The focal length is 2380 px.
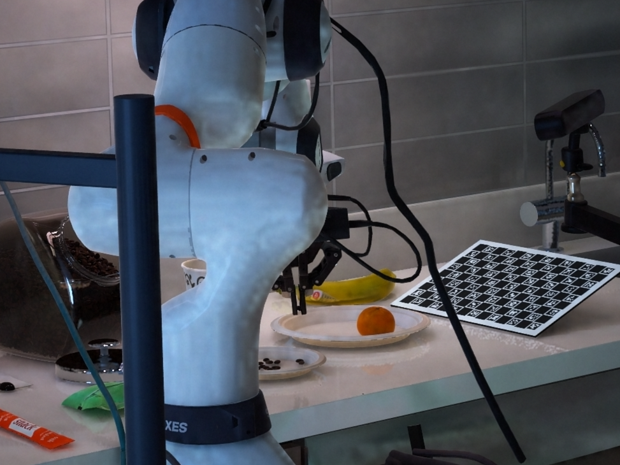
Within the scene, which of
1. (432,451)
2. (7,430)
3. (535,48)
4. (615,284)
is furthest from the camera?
(535,48)

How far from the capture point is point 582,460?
3.242 meters

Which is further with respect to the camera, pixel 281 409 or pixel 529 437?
pixel 529 437

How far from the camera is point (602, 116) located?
403.7 centimetres

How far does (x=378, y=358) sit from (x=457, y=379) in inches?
5.62

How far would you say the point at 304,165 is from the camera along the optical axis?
231.9 cm

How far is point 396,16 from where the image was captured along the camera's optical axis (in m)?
3.732

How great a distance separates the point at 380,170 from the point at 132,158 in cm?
193.0

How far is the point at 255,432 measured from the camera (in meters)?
2.344

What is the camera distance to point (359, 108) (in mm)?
3709

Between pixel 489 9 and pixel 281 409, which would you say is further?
pixel 489 9

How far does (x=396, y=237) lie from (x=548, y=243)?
28.1 cm

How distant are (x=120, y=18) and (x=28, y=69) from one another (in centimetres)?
16.7

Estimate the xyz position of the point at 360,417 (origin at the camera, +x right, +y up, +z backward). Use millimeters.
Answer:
(64, -233, -2996)

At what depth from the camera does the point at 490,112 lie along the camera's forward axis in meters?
3.880

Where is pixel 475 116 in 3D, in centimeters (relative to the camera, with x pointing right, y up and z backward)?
(26.9, 18.8, -386.1)

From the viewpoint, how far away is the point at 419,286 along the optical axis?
11.603 feet
